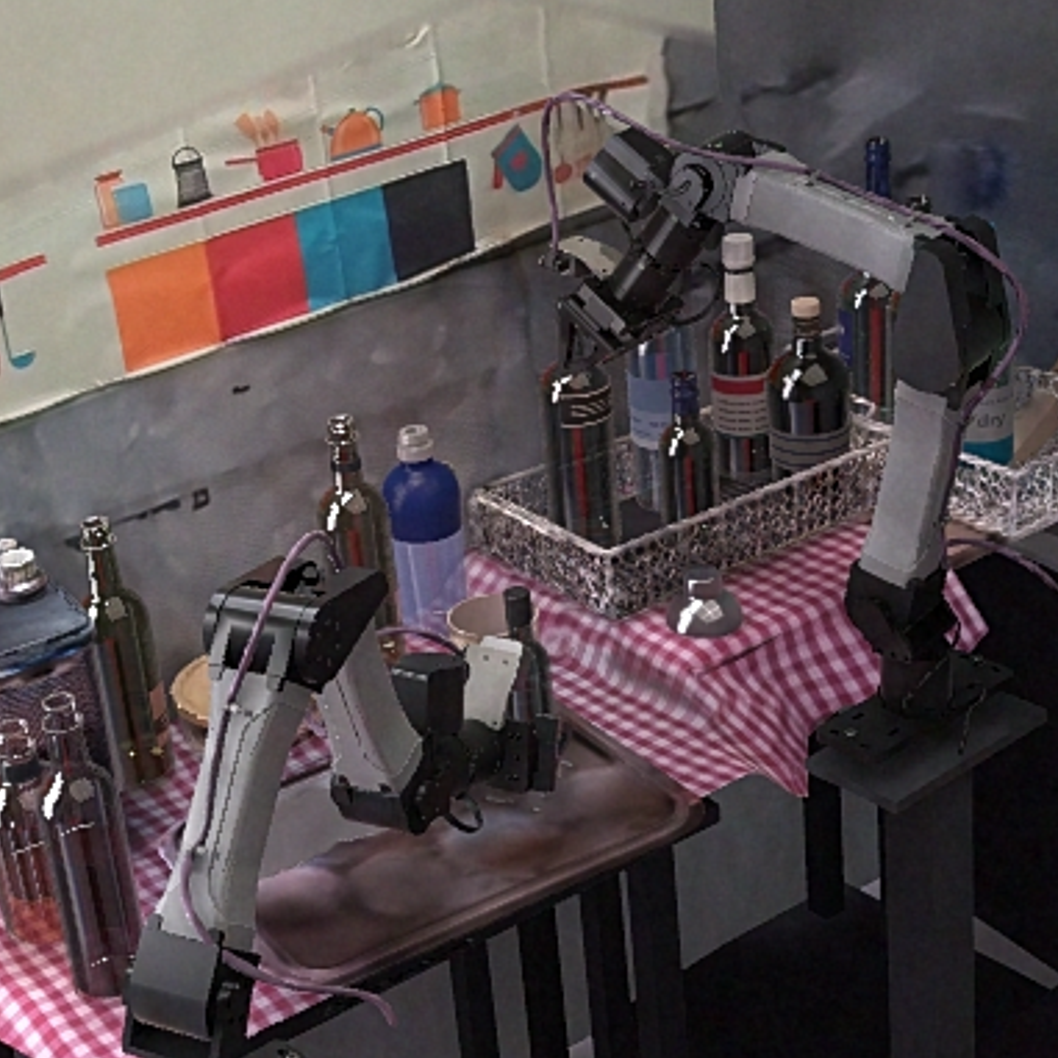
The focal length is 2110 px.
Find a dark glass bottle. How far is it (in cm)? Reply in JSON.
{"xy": [76, 803], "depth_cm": 166.3}
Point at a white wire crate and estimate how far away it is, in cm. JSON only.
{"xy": [642, 587], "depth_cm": 218.4}
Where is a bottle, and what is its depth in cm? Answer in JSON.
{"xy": [690, 479], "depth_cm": 218.6}
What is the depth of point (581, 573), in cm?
214.8
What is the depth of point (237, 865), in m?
1.513
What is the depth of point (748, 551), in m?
2.199
